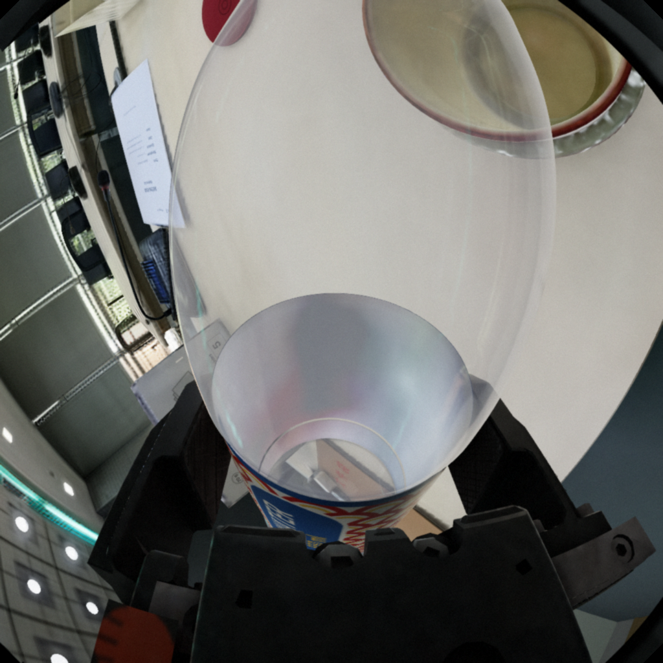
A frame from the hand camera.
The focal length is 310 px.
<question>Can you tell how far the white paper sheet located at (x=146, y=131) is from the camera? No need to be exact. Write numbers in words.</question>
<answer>Thirty-seven centimetres</answer>
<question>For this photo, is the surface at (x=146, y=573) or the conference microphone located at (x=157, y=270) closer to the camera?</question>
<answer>The surface at (x=146, y=573)</answer>
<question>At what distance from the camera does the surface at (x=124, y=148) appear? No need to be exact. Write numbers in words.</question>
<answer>Forty-five centimetres</answer>
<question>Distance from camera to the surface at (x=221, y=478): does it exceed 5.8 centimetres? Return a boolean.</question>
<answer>True</answer>
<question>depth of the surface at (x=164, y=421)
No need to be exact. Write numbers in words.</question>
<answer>Seven centimetres</answer>
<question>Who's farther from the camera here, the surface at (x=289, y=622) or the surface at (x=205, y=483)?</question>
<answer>The surface at (x=205, y=483)</answer>
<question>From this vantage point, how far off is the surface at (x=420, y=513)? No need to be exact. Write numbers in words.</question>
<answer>Forty-seven centimetres</answer>
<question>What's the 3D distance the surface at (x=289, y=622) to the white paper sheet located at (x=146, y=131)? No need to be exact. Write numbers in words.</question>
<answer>Fifty-seven centimetres</answer>
